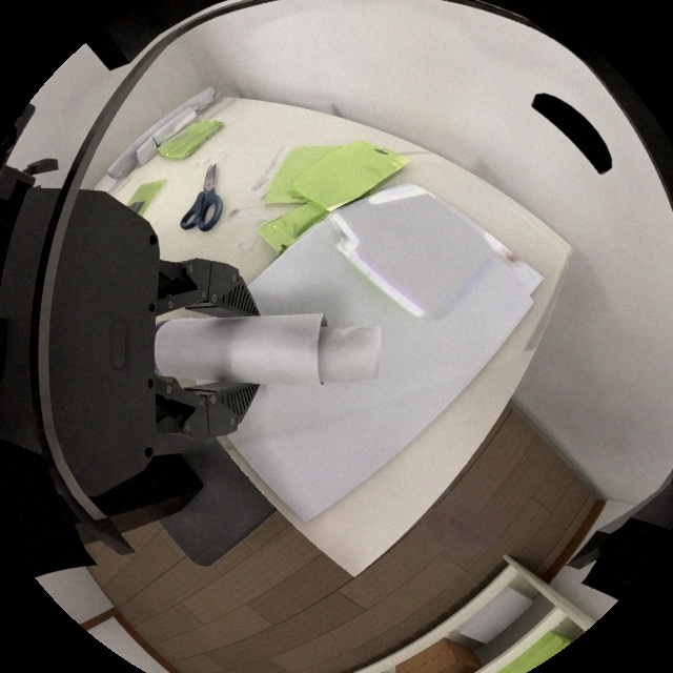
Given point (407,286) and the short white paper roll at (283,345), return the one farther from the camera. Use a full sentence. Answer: Between point (407,286) and the short white paper roll at (283,345), the more distant from the lens is point (407,286).
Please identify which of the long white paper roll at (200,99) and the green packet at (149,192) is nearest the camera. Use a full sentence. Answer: Of the two, the long white paper roll at (200,99) and the green packet at (149,192), the one nearest the camera is the green packet.
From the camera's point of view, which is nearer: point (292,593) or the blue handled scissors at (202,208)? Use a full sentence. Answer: Weighing point (292,593) against the blue handled scissors at (202,208) for camera distance, the nearer is the blue handled scissors at (202,208).
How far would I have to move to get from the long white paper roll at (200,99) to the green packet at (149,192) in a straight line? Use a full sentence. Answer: The estimated distance from the green packet at (149,192) to the long white paper roll at (200,99) is 433 mm.
